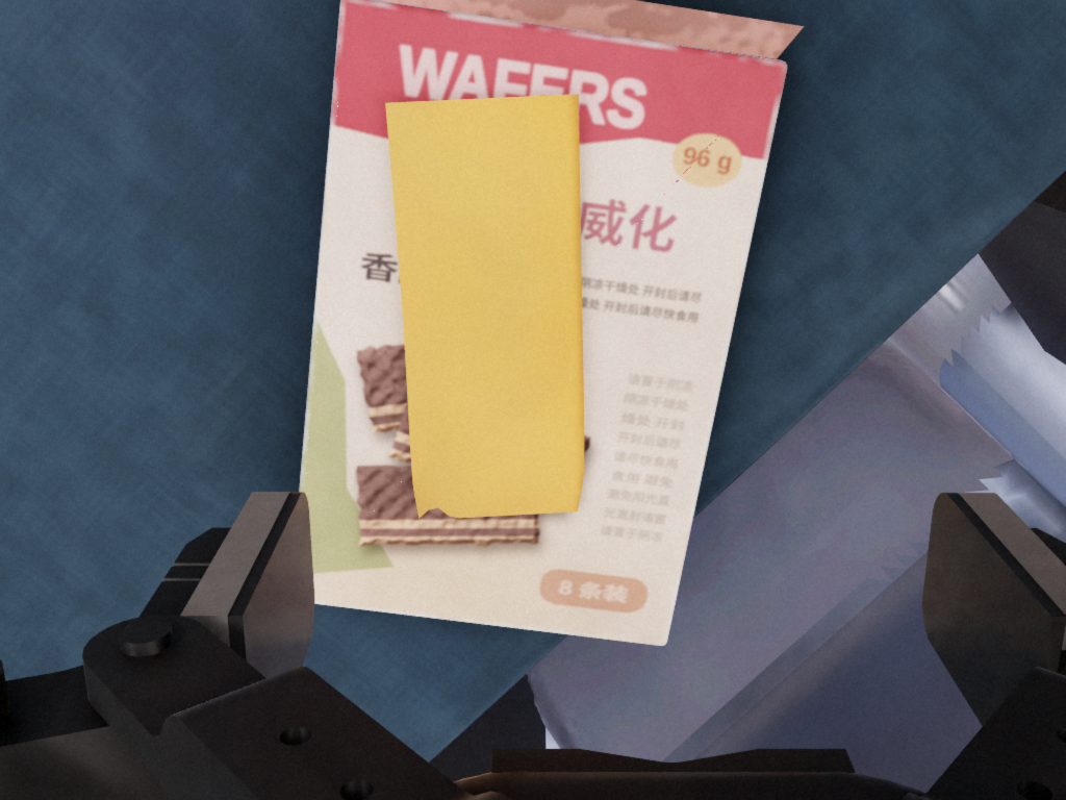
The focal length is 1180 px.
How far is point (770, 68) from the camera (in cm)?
26.7
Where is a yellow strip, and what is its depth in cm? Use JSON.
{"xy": [491, 201], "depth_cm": 27.4}
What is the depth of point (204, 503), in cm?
33.3
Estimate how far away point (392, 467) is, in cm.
29.7
